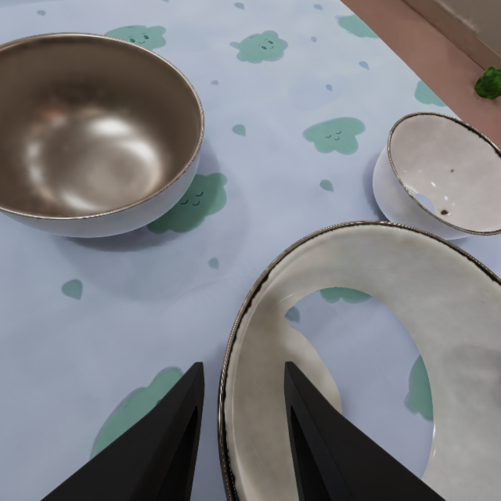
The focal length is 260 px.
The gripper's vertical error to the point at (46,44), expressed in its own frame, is 146 mm up.
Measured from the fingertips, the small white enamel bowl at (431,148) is 249 mm away.
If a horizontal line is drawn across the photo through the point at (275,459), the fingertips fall above it.
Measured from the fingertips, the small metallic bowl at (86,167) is 177 mm away.
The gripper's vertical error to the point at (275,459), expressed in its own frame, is 78 mm down.
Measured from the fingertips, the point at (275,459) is 82 mm away.
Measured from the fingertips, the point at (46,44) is 215 mm away.
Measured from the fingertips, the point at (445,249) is 120 mm away.
